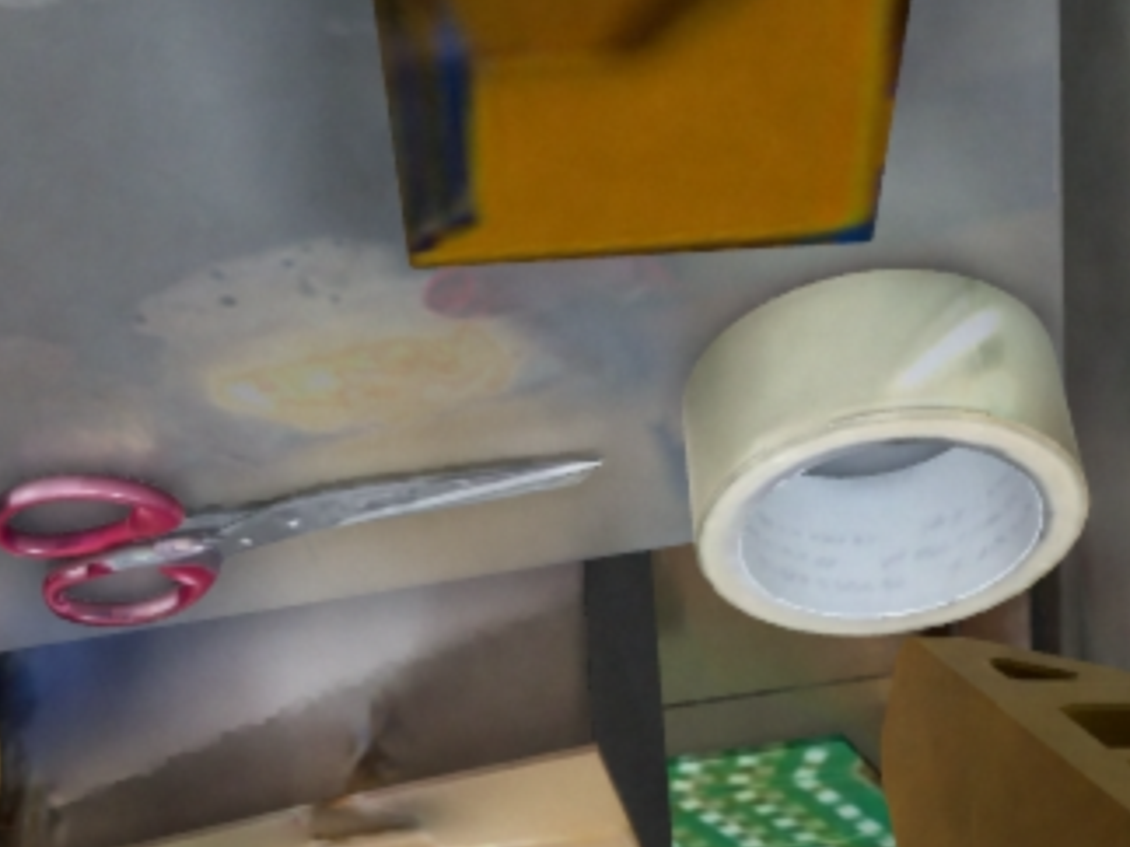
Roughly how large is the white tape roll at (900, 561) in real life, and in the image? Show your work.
True size ≈ 9.3 cm
Edges: (689, 490), (1069, 414)
Apparent size = sqrt((1069 - 689)^2 + (490 - 414)^2) = 388 px
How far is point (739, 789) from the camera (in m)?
1.080
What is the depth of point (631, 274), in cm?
45.2
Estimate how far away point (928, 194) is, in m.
0.428
